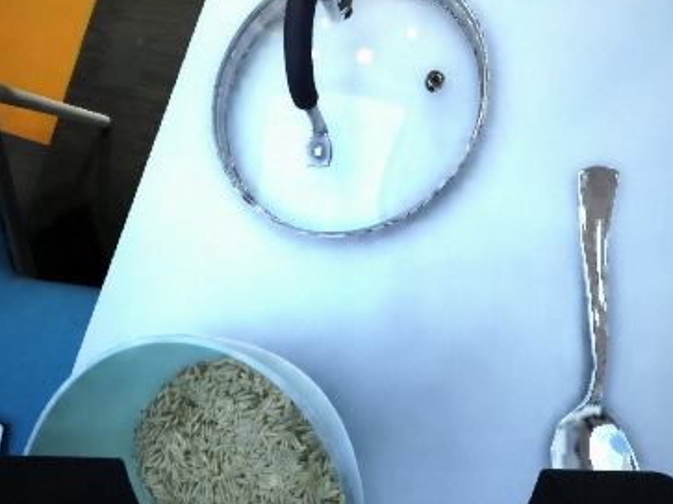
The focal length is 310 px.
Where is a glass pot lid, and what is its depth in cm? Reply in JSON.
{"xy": [379, 110], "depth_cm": 15.9}
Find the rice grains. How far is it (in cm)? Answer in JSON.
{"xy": [238, 473], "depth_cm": 16.1}
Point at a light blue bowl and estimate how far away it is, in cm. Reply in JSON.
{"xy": [134, 369], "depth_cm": 14.8}
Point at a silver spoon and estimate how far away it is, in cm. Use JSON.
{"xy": [570, 447], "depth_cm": 15.2}
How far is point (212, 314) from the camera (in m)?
0.203
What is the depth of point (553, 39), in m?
0.169
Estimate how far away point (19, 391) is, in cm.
45.1
